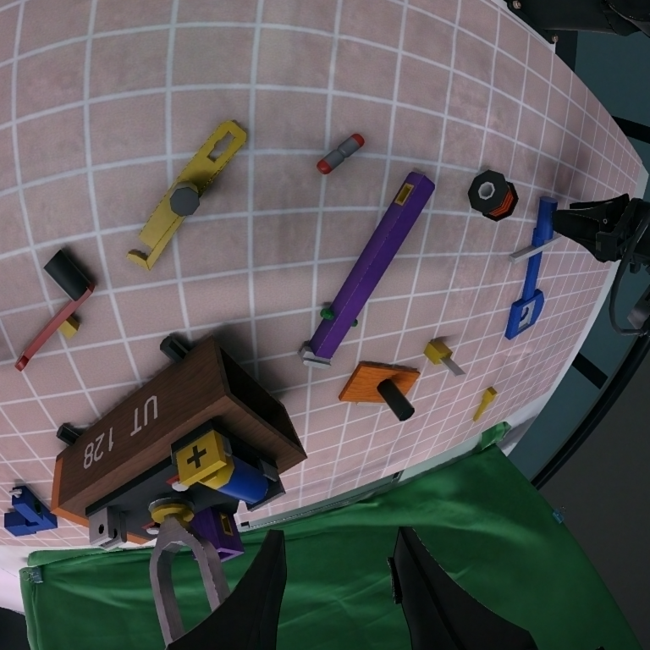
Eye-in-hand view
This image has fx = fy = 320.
Does the box at pixel (184,404) or the long purple bar at pixel (352,288) sit farther from the camera?
The long purple bar.
How far is the coil at pixel (489,189) from me, looking through this camera? Roughly is fine.
23 cm.
how about the fork at pixel (170,515), is it farther than 32 cm from the camera
No.
Let me know the depth of the lever at pixel (62,277). Roughly is fine.
14 cm.
At what distance from the camera does the spot at pixel (514,366) appear? Roughly is fine.
48 cm.
I'm wondering how far the box at pixel (184,404) is from the fork at pixel (170,515). Roughly is fine.
9 cm.
